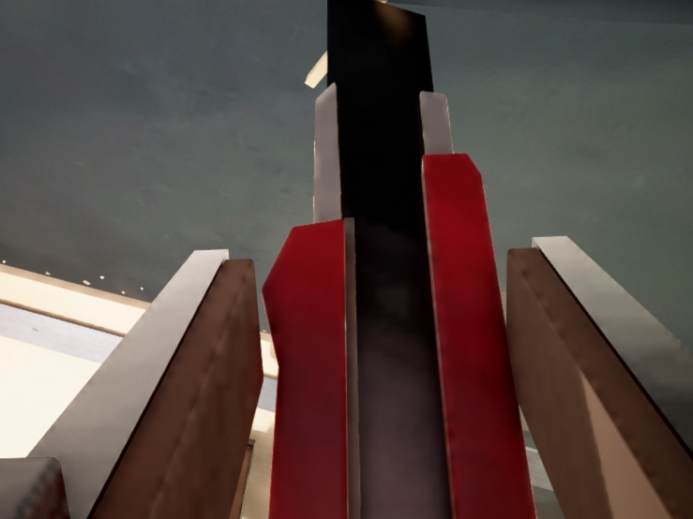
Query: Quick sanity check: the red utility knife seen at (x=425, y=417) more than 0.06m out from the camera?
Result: Yep
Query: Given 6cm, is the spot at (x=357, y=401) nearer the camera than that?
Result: Nope
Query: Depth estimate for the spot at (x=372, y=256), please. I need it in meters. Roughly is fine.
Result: 0.10m
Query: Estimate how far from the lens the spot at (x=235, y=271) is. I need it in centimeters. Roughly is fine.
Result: 8cm
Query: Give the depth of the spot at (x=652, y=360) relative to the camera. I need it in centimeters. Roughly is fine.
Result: 5cm
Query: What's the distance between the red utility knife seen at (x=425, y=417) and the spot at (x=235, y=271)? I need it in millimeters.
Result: 27mm
